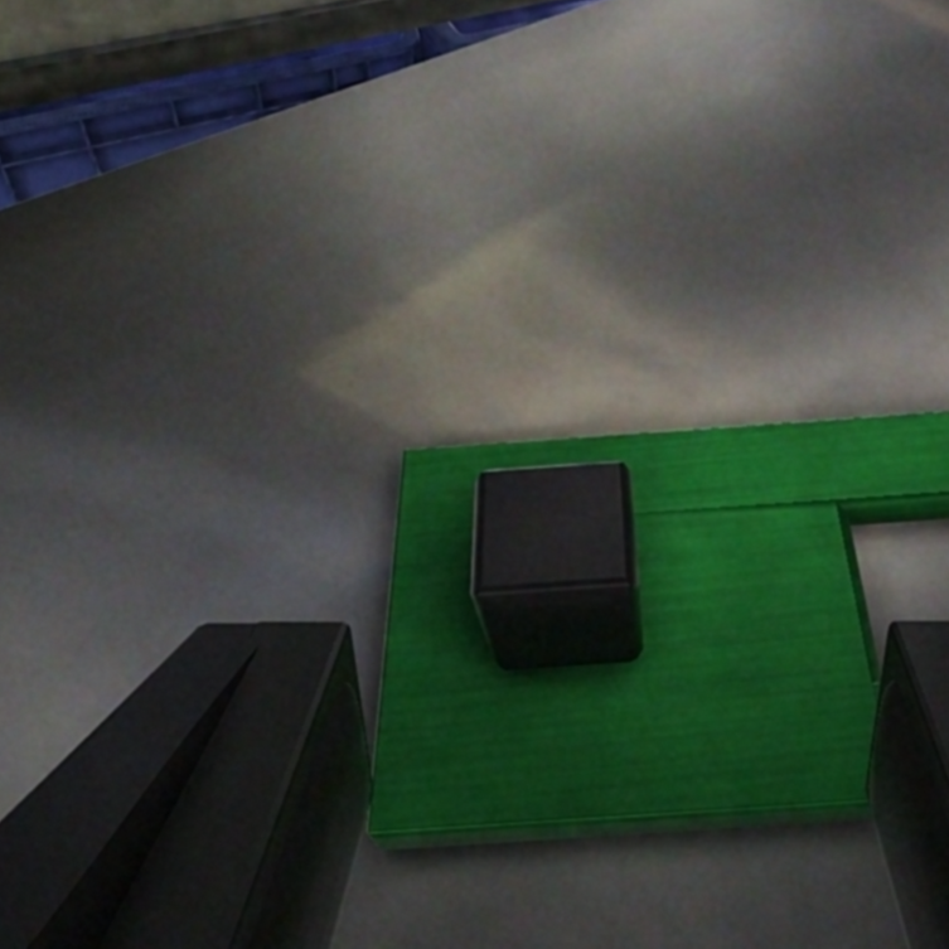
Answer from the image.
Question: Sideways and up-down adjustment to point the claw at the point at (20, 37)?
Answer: left by 12.6 centimetres, then up by 3.8 centimetres

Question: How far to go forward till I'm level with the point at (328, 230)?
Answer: around 15.0 centimetres

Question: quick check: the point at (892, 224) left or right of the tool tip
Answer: right

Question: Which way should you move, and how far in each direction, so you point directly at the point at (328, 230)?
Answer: left by 6.2 centimetres, then up by 0.1 centimetres

